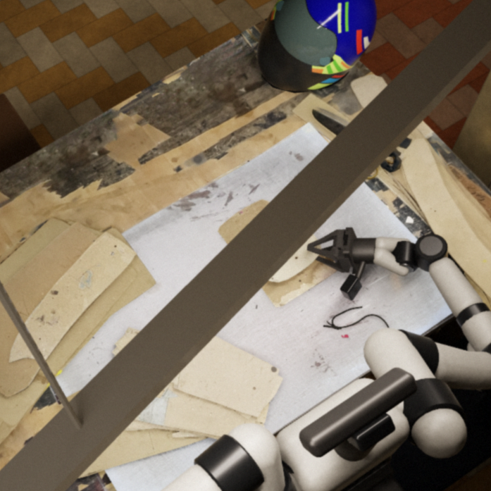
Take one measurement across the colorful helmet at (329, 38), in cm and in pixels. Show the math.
Actual size: about 24.4 cm
Opposite edges: (272, 10), (362, 55)
Size in pixels = sqrt((362 - 272)^2 + (55 - 10)^2) = 101 px
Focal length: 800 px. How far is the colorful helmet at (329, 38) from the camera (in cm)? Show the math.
Depth = focal length * actual size / size in pixels = 800 * 24.4 / 101 = 193.3 cm
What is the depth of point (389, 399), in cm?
108.4
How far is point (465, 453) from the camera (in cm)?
206.1
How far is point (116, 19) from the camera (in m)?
3.398
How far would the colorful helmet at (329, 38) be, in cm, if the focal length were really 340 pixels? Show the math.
Depth = focal length * actual size / size in pixels = 340 * 24.4 / 101 = 82.1 cm
